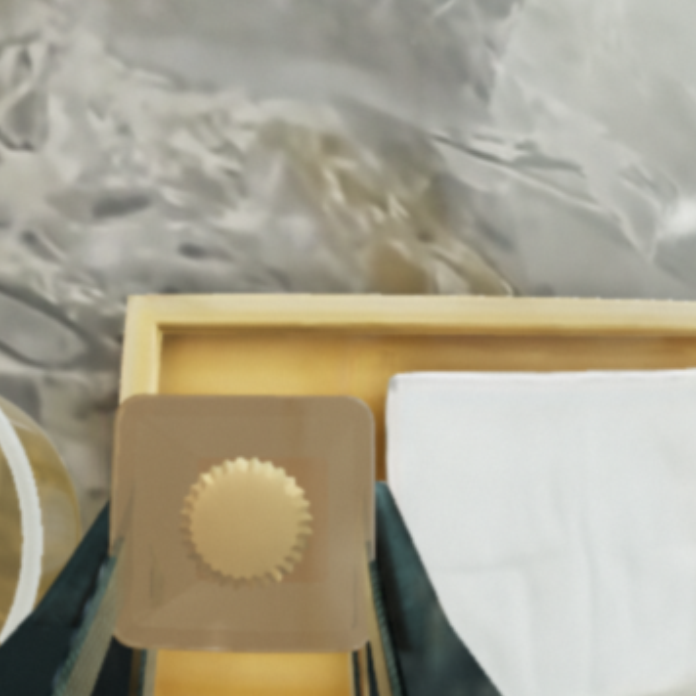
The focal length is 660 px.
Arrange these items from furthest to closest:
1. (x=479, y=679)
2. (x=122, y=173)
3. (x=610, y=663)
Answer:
(x=122, y=173) → (x=610, y=663) → (x=479, y=679)

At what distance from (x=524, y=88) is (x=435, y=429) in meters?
0.151

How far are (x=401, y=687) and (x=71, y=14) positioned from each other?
0.932 ft

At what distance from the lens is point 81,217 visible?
0.219m

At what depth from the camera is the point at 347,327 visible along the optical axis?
19.6 centimetres

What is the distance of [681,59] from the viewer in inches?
10.20

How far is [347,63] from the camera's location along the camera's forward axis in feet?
0.798

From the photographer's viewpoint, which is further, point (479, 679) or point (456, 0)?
point (456, 0)

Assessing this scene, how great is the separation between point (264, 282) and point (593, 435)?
11.4cm

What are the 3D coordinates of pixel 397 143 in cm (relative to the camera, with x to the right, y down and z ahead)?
(1.9, -7.5, 23.4)

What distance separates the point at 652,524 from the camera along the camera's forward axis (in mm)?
176

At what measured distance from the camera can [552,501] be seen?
17.5cm

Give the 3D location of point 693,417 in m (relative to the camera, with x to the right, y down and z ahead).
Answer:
(0.107, 0.021, 0.185)

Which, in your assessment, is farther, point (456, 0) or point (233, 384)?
point (456, 0)

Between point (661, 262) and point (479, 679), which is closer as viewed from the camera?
point (479, 679)

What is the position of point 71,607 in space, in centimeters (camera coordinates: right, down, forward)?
(-3.7, 3.5, 8.0)

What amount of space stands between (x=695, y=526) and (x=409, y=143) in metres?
0.163

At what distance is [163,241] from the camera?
21.8 cm

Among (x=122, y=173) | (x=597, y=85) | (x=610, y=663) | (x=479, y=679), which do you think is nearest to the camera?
(x=479, y=679)

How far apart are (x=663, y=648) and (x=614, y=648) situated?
17 millimetres

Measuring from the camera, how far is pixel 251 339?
0.655 feet

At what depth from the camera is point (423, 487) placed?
173 millimetres

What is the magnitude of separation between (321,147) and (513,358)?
101 millimetres
